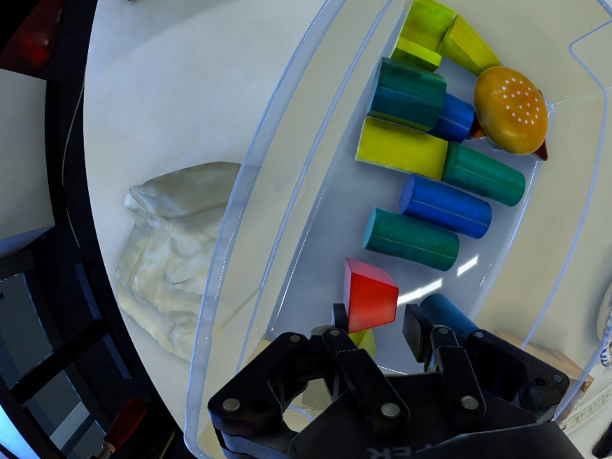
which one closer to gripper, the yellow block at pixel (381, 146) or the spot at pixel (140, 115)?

yellow block at pixel (381, 146)

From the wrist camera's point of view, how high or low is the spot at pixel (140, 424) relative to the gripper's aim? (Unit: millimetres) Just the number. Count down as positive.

245

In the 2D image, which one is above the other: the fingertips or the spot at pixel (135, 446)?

the fingertips

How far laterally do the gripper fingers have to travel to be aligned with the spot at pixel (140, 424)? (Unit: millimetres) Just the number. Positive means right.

-329

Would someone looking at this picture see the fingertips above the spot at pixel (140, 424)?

yes

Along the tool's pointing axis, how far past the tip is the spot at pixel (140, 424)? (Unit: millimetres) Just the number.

80

